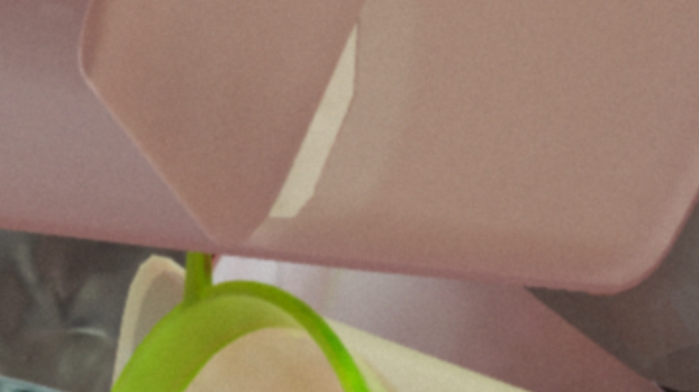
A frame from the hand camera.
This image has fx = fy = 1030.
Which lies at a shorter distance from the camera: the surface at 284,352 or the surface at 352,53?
surface at 352,53
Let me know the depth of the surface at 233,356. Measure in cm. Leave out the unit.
26.6
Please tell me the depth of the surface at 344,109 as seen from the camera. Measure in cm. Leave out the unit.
17.1
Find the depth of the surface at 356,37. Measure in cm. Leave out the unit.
16.6
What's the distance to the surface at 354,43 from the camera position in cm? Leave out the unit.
16.6
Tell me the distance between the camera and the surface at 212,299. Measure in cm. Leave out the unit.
24.7
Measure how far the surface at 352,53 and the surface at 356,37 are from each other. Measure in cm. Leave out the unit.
0.3
